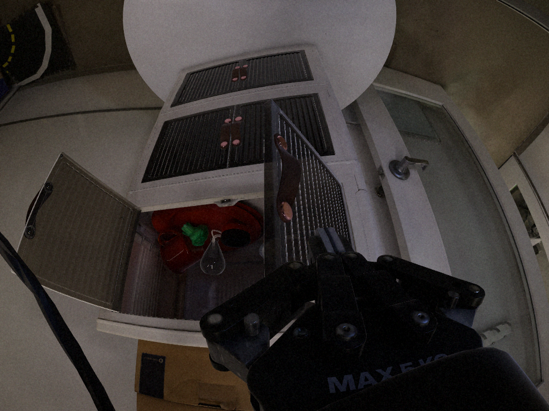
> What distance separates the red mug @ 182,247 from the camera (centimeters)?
Around 52.0 centimeters.
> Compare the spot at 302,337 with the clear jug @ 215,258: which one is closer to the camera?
Should be the spot at 302,337.
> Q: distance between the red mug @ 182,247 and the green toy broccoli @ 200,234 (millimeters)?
Approximately 50 millimeters.
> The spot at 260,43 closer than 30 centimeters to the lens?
no
